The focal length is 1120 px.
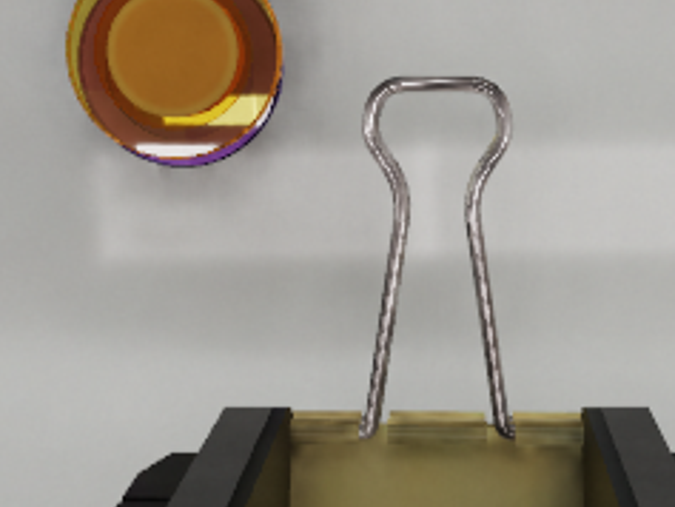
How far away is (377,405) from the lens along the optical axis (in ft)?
0.39

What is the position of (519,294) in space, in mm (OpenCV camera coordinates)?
(29, 7, 175)

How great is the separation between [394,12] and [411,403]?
0.203 feet

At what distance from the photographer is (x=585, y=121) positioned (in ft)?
0.55

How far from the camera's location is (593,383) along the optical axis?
177 mm

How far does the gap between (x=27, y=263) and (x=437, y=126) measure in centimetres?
6.8

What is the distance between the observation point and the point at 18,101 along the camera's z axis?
0.18m

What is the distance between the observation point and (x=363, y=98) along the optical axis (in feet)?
0.56

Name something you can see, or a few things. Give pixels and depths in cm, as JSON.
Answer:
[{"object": "orange disc", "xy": [209, 58], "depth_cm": 15.7}]

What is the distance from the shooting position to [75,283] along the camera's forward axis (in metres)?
0.18

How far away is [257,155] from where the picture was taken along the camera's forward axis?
17.4cm

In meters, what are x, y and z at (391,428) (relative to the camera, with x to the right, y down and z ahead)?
(0.006, 0.018, 0.118)

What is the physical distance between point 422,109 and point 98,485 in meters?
0.08

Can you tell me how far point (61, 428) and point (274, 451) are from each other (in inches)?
3.44

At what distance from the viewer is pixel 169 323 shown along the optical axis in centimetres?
18.2

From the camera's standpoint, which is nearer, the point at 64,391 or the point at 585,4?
the point at 585,4
